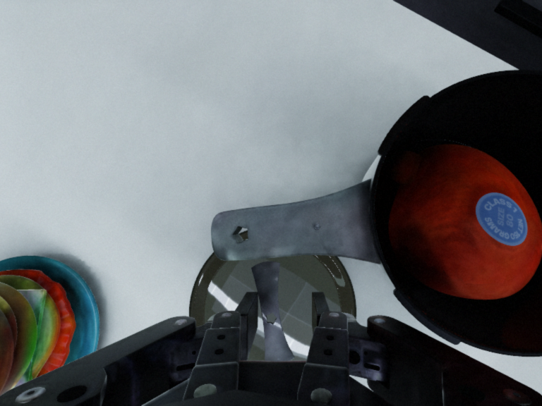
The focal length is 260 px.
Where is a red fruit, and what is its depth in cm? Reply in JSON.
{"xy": [490, 247], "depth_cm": 10.3}
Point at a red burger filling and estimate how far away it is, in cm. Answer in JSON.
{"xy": [68, 328], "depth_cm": 15.8}
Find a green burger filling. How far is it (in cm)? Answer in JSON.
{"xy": [48, 344], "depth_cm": 15.1}
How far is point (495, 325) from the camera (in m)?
0.123
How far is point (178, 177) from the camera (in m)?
0.192
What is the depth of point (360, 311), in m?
0.181
